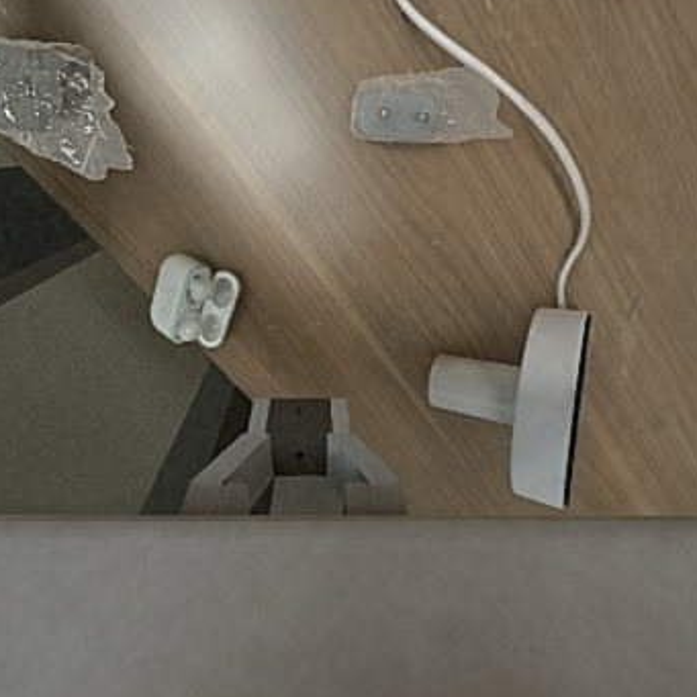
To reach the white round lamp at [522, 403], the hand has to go right.
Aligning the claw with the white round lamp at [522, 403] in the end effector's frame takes 114 mm right and 52 mm down.
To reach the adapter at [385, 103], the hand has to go right.
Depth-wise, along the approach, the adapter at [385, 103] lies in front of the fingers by 109 mm.
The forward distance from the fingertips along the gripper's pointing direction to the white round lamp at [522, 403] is 62 mm.
